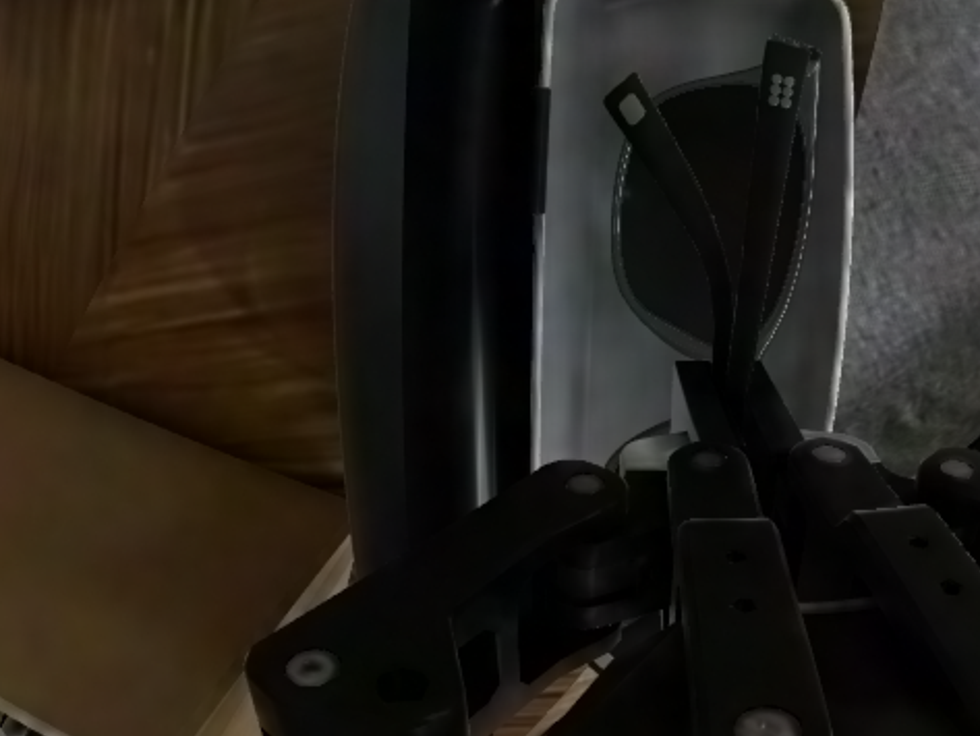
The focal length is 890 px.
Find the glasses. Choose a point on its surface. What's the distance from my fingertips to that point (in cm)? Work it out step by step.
Where the fingertips would meet: pixel (713, 406), depth ≈ 16.9 cm
Glasses: pixel (726, 305), depth ≈ 15.2 cm
Ahead = object depth − fingertip depth = 15.2 − 16.9 = -1.7 cm
Right of the fingertips ≈ -0.1 cm
Down from the fingertips ≈ -1.9 cm
Total distance = √(ahead² + right² + down²) = √((-1.7)² + (-0.1)² + (-1.9)²) = 2.6 cm
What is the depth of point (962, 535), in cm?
11.4
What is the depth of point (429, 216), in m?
0.17
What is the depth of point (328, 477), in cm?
22.5
